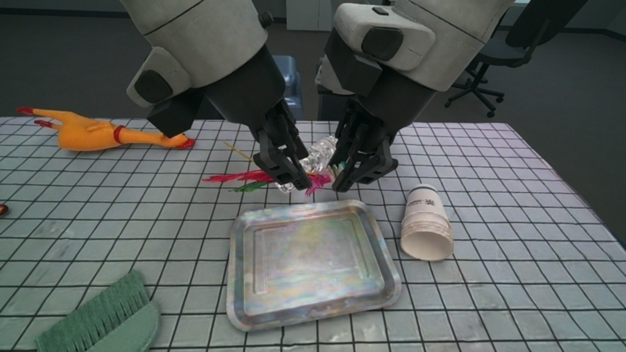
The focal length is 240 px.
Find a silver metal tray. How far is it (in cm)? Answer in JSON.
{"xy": [319, 247], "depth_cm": 40.1}
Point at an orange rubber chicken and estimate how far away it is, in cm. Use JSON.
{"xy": [76, 132], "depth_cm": 48.7}
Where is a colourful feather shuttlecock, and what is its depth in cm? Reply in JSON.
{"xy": [260, 175], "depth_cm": 31.9}
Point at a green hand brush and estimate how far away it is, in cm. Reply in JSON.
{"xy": [142, 325], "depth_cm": 30.8}
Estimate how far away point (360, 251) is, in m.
0.40
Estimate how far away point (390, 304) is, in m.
0.34
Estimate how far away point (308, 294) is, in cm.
35.0
